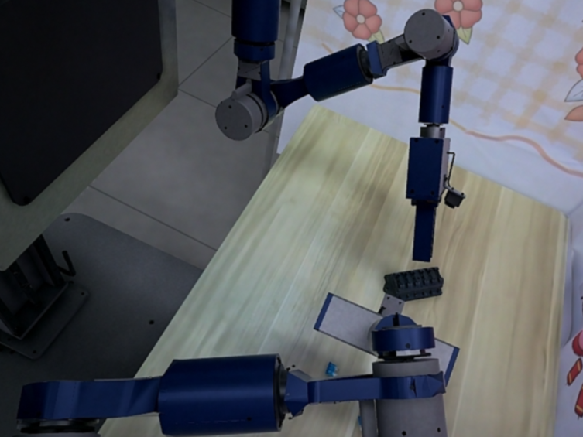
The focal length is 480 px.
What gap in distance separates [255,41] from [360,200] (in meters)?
0.378

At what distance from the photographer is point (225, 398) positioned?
1.199ft

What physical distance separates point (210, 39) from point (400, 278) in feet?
6.134

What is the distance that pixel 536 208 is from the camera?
98.4 centimetres

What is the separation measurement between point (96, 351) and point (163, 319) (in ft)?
0.487

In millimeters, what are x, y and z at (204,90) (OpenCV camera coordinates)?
(-370, -550, 2103)

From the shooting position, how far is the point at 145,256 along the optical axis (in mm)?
1205

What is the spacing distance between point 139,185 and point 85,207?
0.194 metres

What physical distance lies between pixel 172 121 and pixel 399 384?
70.23 inches

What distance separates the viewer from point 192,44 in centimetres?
226.7

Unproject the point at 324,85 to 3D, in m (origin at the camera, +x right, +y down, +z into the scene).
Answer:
(0.048, -0.195, 0.702)

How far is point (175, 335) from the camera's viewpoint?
2.353ft

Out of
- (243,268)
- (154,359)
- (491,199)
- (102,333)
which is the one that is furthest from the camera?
(102,333)

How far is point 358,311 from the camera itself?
20.70 inches

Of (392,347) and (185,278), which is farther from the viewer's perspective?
(185,278)

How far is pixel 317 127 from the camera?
1.015 m

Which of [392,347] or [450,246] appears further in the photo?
[450,246]

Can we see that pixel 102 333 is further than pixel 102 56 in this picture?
Yes

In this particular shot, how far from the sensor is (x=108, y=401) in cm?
38.8

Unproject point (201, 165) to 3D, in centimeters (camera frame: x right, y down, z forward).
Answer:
(-34.0, -20.4, 186.7)

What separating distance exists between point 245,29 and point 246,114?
11.4 cm

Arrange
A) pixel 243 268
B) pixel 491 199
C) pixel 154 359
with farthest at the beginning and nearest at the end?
pixel 491 199 > pixel 243 268 > pixel 154 359

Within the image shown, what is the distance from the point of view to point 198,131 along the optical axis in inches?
77.24
